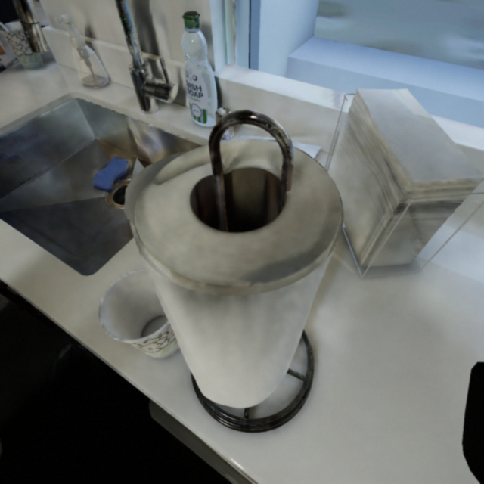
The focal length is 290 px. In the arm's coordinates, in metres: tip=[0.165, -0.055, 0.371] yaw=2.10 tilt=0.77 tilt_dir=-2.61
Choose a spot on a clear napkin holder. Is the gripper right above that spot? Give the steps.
Clear napkin holder: at (390, 248)
Going straight down, the gripper lands at: (243, 442)
Offset right in the image ≈ 0.208 m
Offset up in the image ≈ 0.220 m
Image right, in the arm's axes = (cos(yaw), sin(yaw)) = (cos(2.10), sin(2.10)) = (-0.505, 0.863)
Image up, in the arm's axes = (-sin(yaw), cos(yaw)) = (-0.863, -0.505)
Move = offset right · image right + offset up · image up = 0.208 · (-0.505, 0.863) + 0.220 · (-0.863, -0.505) = (-0.295, 0.068) m
Goal = tip + move = (0.165, -0.055) + (-0.295, 0.068) = (-0.130, 0.013) m
Distance to move = √((-0.295)² + 0.068²) = 0.303 m
Lined up (within 0.02 m)? 0.303 ≥ 0.02, so no
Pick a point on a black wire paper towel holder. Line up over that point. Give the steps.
Black wire paper towel holder: at (262, 120)
Going straight down, the gripper lands at: (243, 442)
Offset right in the image ≈ 0.008 m
Offset up in the image ≈ 0.086 m
Image right, in the arm's axes = (cos(yaw), sin(yaw)) = (cos(2.10), sin(2.10)) = (-0.505, 0.863)
Image up, in the arm's axes = (-sin(yaw), cos(yaw)) = (-0.863, -0.505)
Move = offset right · image right + offset up · image up = 0.008 · (-0.505, 0.863) + 0.086 · (-0.863, -0.505) = (-0.078, -0.037) m
Goal = tip + move = (0.165, -0.055) + (-0.078, -0.037) = (0.087, -0.092) m
Distance to move = √((-0.078)² + (-0.037)²) = 0.086 m
Already lined up (within 0.02 m)? 0.086 ≥ 0.02, so no
